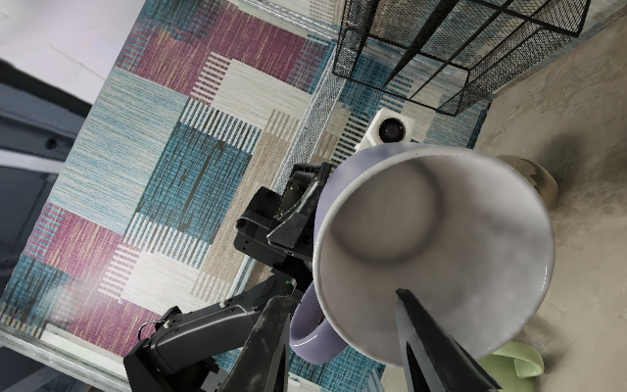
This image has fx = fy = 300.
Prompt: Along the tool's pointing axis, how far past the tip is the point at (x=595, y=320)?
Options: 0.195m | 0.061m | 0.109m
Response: 0.109m

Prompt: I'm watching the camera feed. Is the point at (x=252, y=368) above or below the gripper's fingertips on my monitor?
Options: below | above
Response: below

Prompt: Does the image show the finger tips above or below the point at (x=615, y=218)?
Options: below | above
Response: below

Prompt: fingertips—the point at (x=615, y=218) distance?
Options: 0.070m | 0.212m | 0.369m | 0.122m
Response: 0.369m

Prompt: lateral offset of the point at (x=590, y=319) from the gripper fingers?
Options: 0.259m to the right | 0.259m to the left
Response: 0.259m to the right

